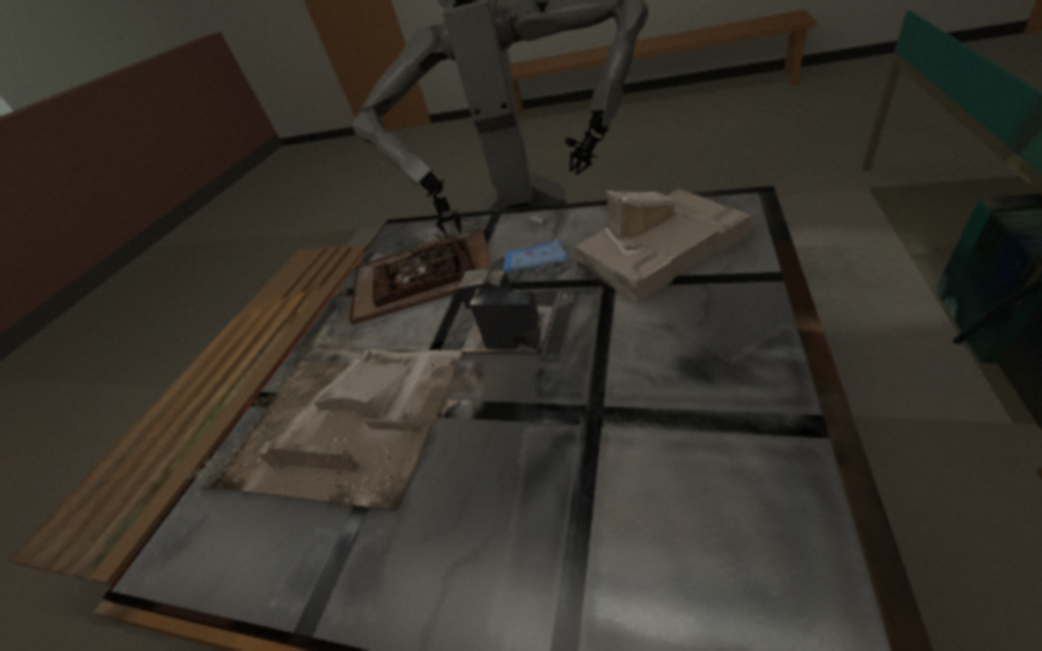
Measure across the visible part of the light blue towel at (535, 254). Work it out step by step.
Real size: about 25.4 cm
Endpoints: (504, 261), (564, 249)
Apparent size = sqrt((564 - 504)^2 + (261 - 249)^2) = 61 px
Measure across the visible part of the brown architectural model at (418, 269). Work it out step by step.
Real size: about 43.0 cm
Endpoints: (373, 284), (468, 253)
Apparent size = sqrt((468 - 373)^2 + (284 - 253)^2) = 100 px
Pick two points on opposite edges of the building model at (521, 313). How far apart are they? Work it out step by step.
Real size: about 37.0 cm
Endpoints: (465, 308), (569, 318)
Apparent size = sqrt((569 - 465)^2 + (318 - 308)^2) = 104 px
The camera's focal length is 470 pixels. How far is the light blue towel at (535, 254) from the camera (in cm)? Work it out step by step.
Depth = focal length * real size / apparent size = 470 * 25.4 / 61 = 195.7 cm
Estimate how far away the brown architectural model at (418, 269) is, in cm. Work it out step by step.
Depth = focal length * real size / apparent size = 470 * 43.0 / 100 = 202.1 cm
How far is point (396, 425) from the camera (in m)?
1.42
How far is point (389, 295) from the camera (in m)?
1.92
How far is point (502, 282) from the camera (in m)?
1.58
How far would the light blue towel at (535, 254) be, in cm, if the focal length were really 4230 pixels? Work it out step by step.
Depth = focal length * real size / apparent size = 4230 * 25.4 / 61 = 1761.3 cm
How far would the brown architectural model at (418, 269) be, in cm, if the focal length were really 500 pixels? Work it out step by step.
Depth = focal length * real size / apparent size = 500 * 43.0 / 100 = 215.0 cm
